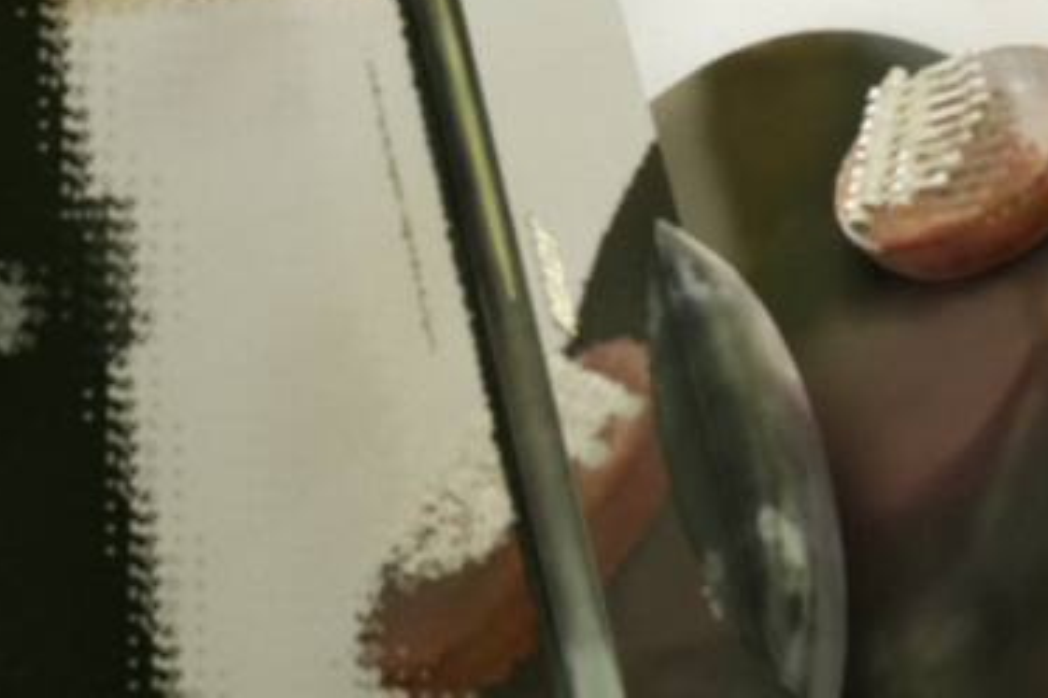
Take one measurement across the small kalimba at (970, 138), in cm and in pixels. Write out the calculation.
True size ≈ 6.0 cm
Edge pixels: (909, 274), (1015, 42)
Size in pixels = sqrt((1015 - 909)^2 + (274 - 42)^2) = 255 px
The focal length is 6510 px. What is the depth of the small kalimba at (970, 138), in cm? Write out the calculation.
Distance from the camera = focal length * true size / size in pixels = 6510 * 6.0 / 255 = 153.2 cm
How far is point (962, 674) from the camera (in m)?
1.406
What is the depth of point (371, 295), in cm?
133.5
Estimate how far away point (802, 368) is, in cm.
151.6
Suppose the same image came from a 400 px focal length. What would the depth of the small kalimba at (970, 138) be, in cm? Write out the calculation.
Distance from the camera = focal length * true size / size in pixels = 400 * 6.0 / 255 = 9.4 cm
